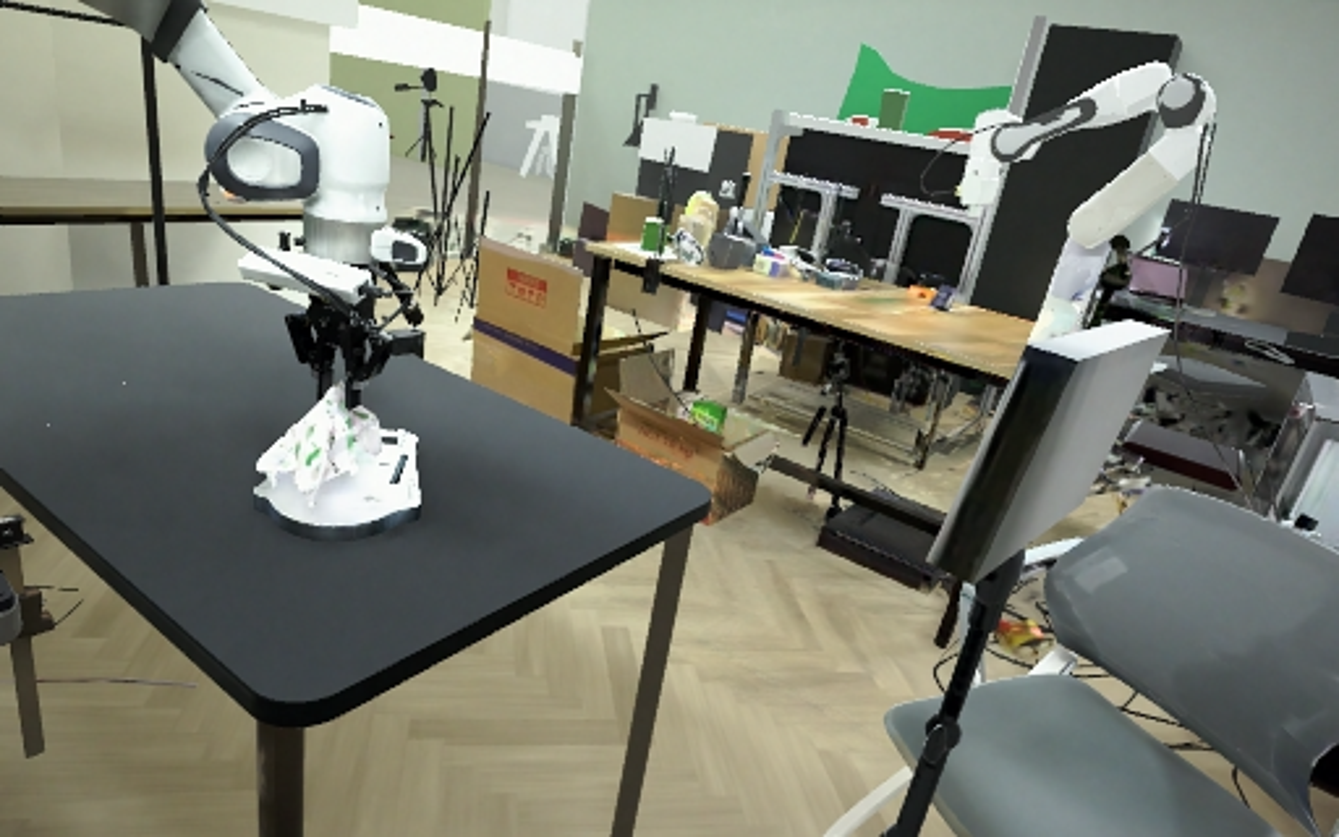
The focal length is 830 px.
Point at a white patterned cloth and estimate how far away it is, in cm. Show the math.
Position in the image: (351, 425)
Opposite edges: (297, 424), (343, 470)
Apparent size = sqrt((343 - 297)^2 + (470 - 424)^2) = 65 px
Real size: about 7.8 cm
Depth = focal length * real size / apparent size = 830 * 7.8 / 65 = 99.6 cm
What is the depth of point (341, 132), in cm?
86.6
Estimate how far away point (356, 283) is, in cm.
85.6
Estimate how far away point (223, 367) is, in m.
1.37
